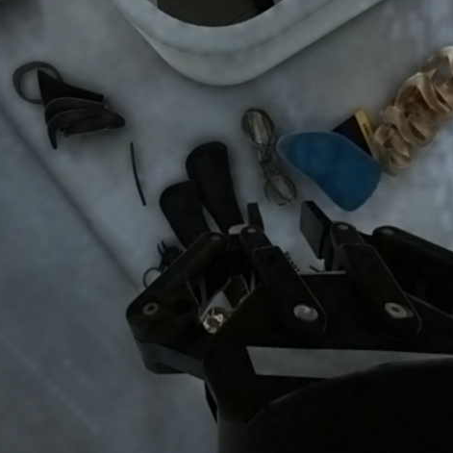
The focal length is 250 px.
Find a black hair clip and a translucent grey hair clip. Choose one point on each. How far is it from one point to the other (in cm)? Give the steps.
Black hair clip: pixel (49, 94), depth ~ 17.7 cm
Translucent grey hair clip: pixel (256, 116), depth ~ 18.2 cm
Gap across the image ~ 15.1 cm
Depth gap = 18.2 - 17.7 = 0.5 cm
Total distance = sqrt(gap across the image**2 + depth gap**2) = sqrt(15.1**2 + 0.5**2) = 15.1 cm
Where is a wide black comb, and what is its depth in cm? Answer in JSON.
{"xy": [210, 179], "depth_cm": 19.7}
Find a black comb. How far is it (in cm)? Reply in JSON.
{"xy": [182, 211], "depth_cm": 20.4}
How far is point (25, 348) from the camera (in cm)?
13.2
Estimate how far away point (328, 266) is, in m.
0.129
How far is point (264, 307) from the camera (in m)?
0.079
